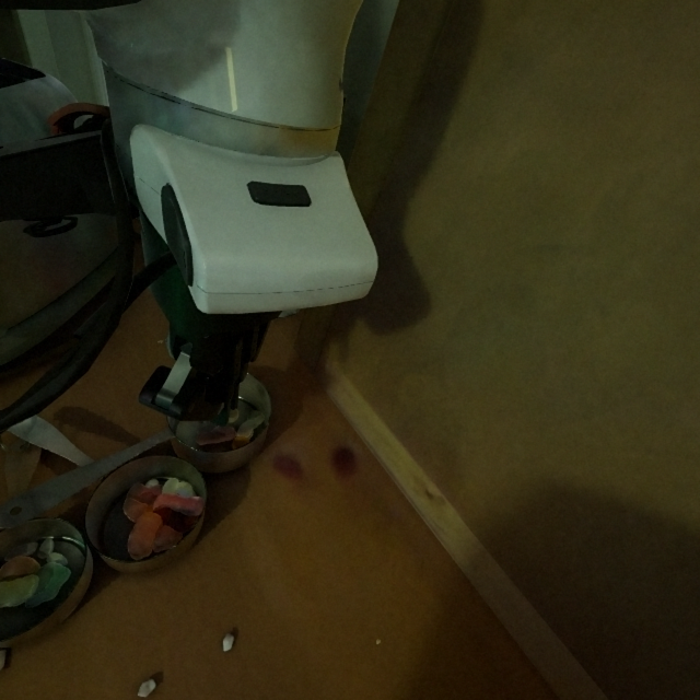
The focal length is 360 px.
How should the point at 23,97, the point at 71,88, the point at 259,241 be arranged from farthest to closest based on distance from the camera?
the point at 71,88, the point at 23,97, the point at 259,241

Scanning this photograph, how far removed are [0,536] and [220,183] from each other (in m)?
0.254

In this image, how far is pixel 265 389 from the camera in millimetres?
324

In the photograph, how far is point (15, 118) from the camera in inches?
10.32

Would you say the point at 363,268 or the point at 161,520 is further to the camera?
the point at 161,520

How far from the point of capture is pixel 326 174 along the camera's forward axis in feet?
0.449

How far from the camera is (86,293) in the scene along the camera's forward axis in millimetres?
363

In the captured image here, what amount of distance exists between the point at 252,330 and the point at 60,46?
1720mm

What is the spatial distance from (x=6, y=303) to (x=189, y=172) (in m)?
0.274

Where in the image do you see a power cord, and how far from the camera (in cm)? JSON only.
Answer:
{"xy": [39, 359], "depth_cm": 31.7}

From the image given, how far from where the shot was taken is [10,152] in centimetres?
14.0

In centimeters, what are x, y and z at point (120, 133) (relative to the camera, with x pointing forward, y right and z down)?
(12.6, -8.1, -7.7)

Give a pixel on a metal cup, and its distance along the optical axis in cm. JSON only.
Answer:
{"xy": [111, 545], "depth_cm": 24.2}

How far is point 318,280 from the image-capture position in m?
0.116

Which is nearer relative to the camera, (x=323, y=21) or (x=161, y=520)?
(x=323, y=21)

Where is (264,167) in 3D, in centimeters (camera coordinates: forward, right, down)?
(12.4, -3.0, -6.3)

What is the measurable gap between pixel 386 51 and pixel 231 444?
0.323 metres

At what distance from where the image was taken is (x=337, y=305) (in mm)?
340

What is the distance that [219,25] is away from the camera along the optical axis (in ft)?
0.322
